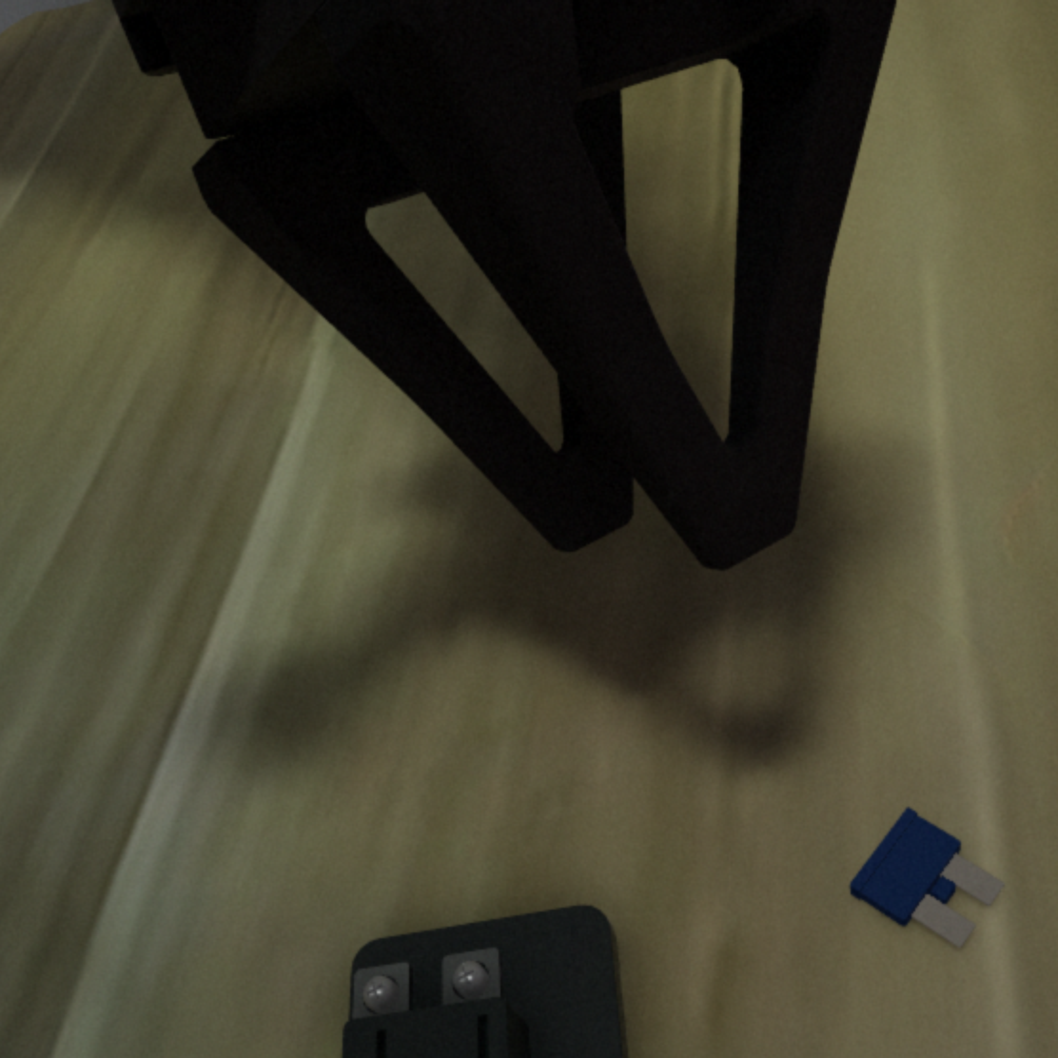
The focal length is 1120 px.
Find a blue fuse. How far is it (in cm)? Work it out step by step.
Pixel: (912, 853)
Edge pixels: (899, 924), (958, 839)
Size in the image = sqrt((958 - 899)**2 + (924 - 839)**2) = 103 px
Real size ~ 1.8 cm
Distance from the camera = focal length * real size / size in the image = 1120 * 1.8 / 103 = 19.6 cm
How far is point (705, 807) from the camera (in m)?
0.208
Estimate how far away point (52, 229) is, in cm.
41.1
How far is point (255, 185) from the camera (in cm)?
15.2
